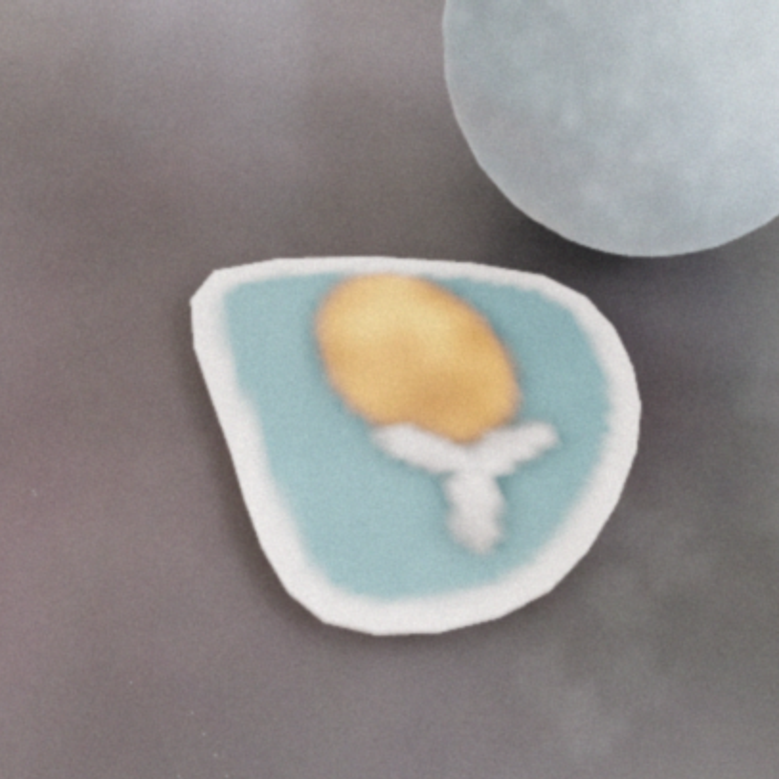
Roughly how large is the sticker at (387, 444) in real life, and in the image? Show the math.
Real size ≈ 4.7 cm
Endpoints: (230, 449), (637, 437)
Size in pixels = √((637 − 230)² + (449 − 437)²) = 407 px
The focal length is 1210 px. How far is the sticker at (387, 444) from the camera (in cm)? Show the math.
Distance from the camera = focal length × real size ÷ size in pixels = 1210 × 4.7 ÷ 407 = 14.0 cm
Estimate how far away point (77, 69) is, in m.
0.198
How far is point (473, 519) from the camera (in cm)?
13.2
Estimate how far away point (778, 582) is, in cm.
13.2
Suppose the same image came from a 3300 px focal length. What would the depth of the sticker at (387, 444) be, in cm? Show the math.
Distance from the camera = focal length × real size ÷ size in pixels = 3300 × 4.7 ÷ 407 = 38.1 cm
